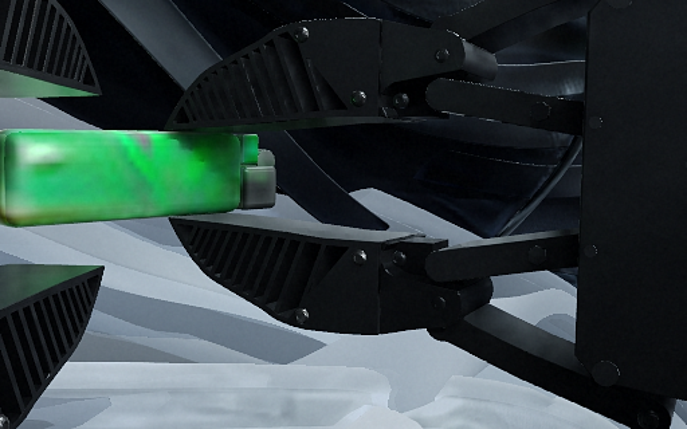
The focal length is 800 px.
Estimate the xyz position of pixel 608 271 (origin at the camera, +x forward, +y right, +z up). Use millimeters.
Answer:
(151, 50, -11)

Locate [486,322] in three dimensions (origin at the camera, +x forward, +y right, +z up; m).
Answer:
(0.185, 0.033, -0.025)

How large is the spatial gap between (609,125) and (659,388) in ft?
0.163

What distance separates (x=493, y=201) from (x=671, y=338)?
0.325 metres

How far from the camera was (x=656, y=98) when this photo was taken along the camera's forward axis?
14.6 cm

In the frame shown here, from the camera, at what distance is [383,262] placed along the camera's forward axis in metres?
0.189

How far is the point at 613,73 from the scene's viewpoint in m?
0.149

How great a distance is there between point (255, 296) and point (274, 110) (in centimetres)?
4.7

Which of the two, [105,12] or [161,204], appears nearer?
[161,204]

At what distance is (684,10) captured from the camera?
143 millimetres

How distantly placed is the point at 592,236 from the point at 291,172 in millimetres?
214

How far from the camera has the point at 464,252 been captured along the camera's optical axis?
17.7cm

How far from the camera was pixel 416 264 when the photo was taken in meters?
0.190

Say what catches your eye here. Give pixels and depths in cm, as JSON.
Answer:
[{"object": "green lighter", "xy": [168, 173], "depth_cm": 21.0}]

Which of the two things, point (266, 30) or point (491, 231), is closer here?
point (266, 30)

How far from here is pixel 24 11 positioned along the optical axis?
145 mm

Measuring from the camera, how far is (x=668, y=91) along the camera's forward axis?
5.70 inches

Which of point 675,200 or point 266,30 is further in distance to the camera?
point 266,30
